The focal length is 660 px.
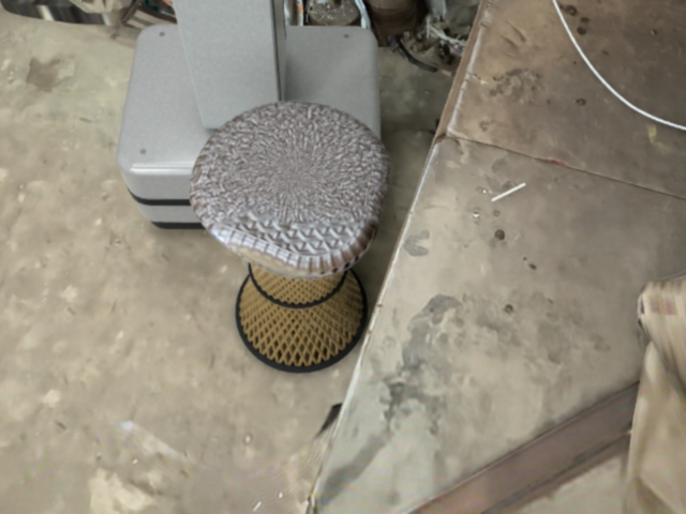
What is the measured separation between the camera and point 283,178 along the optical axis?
3.196 ft

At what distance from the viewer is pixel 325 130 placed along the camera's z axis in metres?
1.018

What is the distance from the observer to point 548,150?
0.643 m

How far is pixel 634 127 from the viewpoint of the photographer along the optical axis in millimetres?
658

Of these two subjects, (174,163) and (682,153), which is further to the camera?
(174,163)

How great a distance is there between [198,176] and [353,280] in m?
0.507

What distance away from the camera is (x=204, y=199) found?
0.951 m

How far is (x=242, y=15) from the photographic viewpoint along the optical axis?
1034mm

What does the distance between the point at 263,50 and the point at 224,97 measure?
146 mm

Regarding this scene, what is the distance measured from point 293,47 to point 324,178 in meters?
0.560

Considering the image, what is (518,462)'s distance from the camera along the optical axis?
49.9 cm

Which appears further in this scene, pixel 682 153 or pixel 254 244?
pixel 254 244

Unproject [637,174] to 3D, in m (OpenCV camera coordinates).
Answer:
(0.275, -0.078, 0.634)

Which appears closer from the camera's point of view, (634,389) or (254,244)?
(634,389)

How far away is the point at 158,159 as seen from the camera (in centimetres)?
128.4

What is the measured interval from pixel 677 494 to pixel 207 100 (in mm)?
992

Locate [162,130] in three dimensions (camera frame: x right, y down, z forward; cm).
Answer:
(-36.2, -25.4, 131.5)
